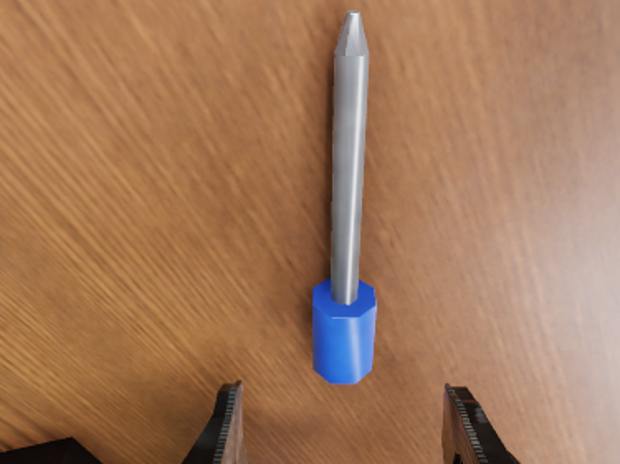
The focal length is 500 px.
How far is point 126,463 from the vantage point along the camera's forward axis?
196 mm

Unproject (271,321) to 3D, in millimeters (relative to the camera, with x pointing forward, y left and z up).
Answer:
(147, 11, -25)

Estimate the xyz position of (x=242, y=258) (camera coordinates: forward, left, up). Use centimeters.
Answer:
(13.2, 1.8, -0.6)

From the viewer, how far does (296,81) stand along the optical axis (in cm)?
10.2

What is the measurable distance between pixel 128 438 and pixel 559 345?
15.0 centimetres

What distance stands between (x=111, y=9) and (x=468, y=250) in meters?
0.099

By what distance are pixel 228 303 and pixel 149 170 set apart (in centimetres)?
4.5

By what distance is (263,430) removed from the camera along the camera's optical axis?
18.1 centimetres

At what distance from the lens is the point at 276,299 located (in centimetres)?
14.1

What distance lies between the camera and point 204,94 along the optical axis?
0.104 meters

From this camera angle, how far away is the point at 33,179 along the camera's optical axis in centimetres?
11.8

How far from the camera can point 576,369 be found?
0.159 m

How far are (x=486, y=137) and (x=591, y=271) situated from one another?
0.176 feet

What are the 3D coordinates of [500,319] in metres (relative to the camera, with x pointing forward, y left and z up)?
(0.146, -0.055, -0.025)

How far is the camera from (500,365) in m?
0.158

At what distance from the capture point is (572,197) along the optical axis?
119 millimetres

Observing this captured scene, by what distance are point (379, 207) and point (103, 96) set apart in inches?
2.63
